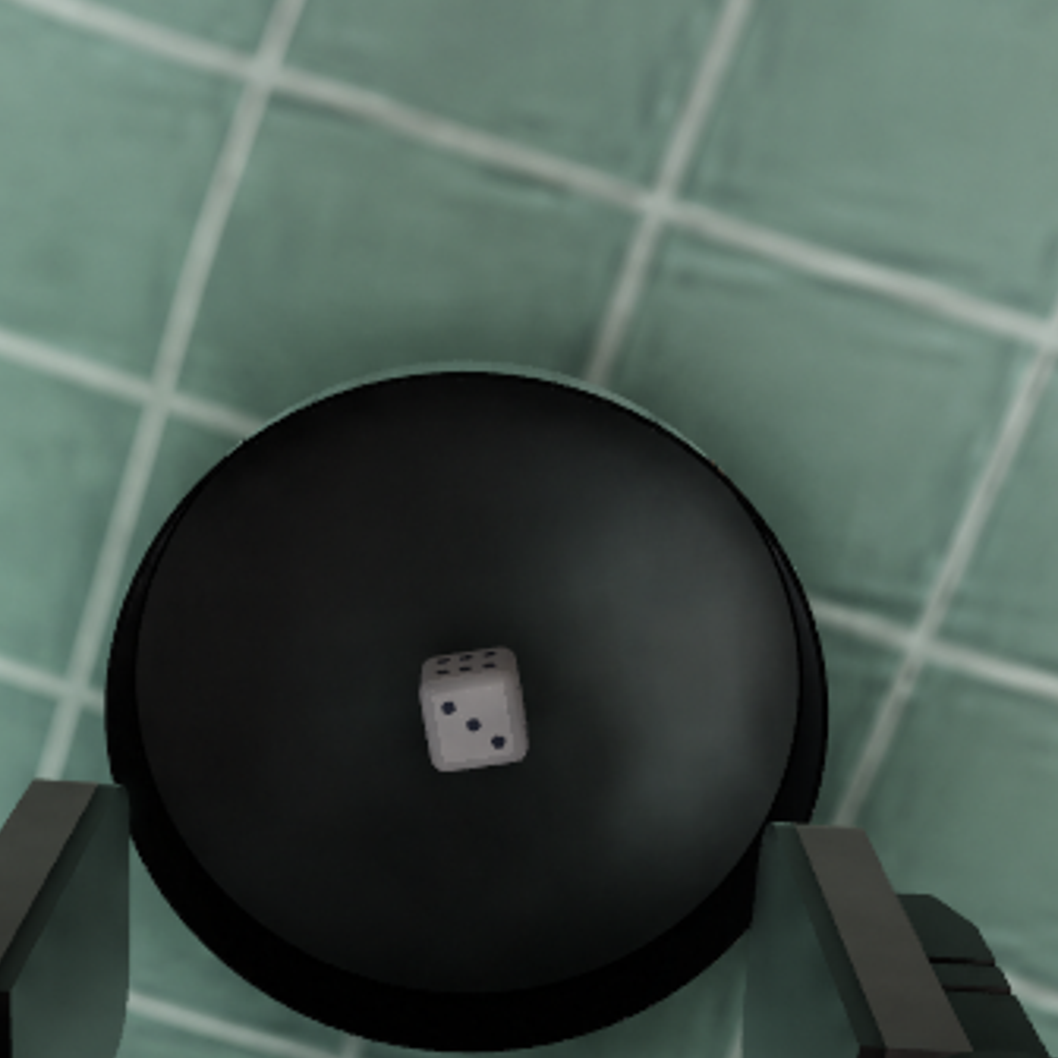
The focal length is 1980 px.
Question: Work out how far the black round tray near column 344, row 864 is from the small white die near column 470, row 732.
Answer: 29 mm.

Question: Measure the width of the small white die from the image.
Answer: 12 mm.

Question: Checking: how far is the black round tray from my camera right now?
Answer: 248 mm.

